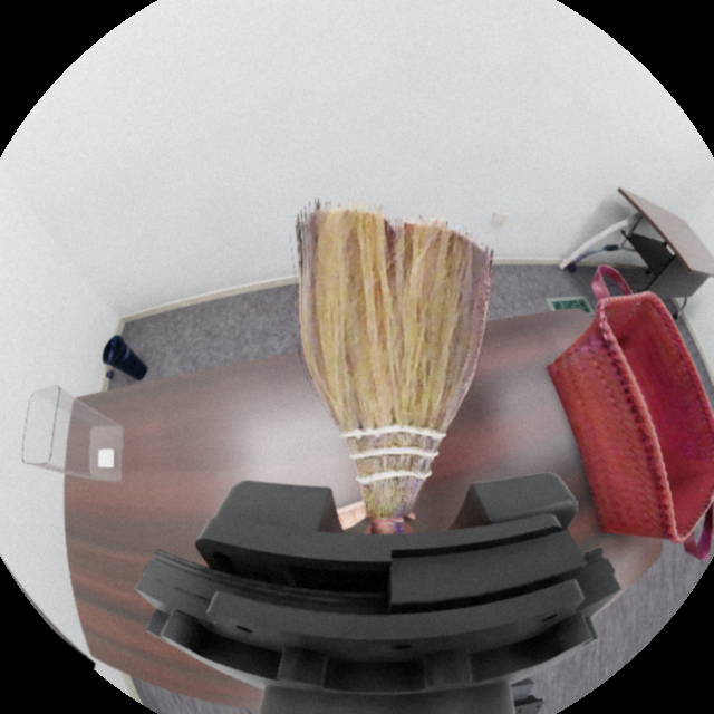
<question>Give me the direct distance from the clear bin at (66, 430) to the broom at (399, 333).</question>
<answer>46.1 centimeters</answer>
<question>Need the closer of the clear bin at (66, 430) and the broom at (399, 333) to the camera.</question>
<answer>the broom</answer>
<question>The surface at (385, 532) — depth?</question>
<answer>12.5 centimeters</answer>
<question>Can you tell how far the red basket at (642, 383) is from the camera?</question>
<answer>36.2 centimeters</answer>
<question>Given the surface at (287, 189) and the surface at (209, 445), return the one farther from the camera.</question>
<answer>the surface at (287, 189)</answer>
